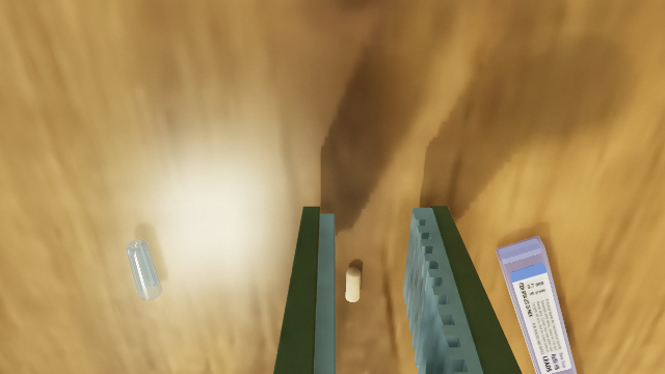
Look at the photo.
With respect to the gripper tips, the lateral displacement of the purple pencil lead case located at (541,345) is 4.8 cm right.
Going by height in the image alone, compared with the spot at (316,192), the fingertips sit lower.
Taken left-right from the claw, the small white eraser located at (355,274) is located 0.3 cm left.
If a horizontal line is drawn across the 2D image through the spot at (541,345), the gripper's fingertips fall above it.
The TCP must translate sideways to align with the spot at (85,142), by 6.1 cm left.
